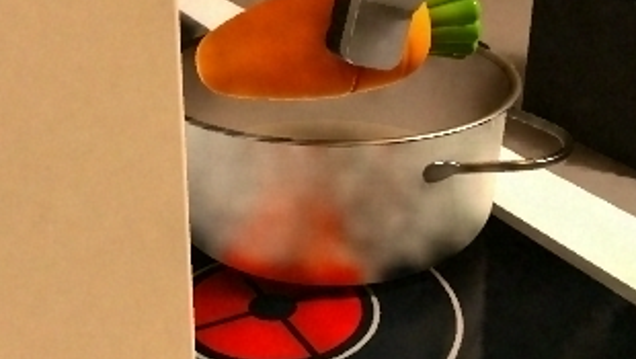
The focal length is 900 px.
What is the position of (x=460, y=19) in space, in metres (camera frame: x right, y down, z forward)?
(0.043, -0.049, 0.273)

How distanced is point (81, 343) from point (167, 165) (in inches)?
1.05

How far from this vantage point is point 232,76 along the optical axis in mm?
259

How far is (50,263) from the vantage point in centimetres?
11.1

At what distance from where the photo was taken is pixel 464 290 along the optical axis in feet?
0.884

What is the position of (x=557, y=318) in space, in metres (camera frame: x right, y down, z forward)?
(0.067, 0.039, 0.257)

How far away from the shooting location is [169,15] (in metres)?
0.106

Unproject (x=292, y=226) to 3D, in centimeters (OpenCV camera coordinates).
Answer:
(-0.7, 1.3, 25.2)

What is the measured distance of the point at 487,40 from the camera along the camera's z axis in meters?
0.928

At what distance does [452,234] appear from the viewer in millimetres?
268

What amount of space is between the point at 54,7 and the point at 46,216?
2.6 centimetres

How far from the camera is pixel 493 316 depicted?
25.7 cm

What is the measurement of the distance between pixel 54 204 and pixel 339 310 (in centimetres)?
15.8

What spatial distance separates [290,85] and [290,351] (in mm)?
77

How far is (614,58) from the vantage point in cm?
63.0

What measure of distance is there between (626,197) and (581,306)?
14.20 inches

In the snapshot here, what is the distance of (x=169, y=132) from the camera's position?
0.369ft
